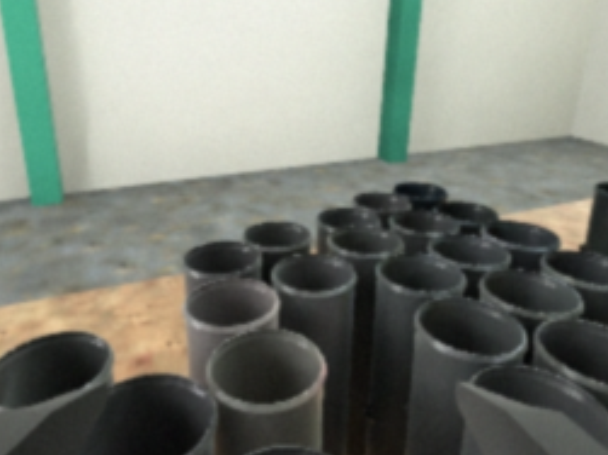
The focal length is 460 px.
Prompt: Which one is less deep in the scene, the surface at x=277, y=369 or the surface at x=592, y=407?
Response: the surface at x=592, y=407

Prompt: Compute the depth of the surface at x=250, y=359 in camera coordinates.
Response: 407 millimeters

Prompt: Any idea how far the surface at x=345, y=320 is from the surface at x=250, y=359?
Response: 116 millimeters

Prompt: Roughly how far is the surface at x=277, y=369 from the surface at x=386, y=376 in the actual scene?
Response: 142 millimeters

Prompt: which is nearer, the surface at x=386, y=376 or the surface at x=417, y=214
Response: the surface at x=386, y=376

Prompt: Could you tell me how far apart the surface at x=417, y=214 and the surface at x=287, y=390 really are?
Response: 337 millimeters

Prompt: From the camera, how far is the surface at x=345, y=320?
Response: 483 millimeters

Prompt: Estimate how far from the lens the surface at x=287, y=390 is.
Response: 420 millimeters

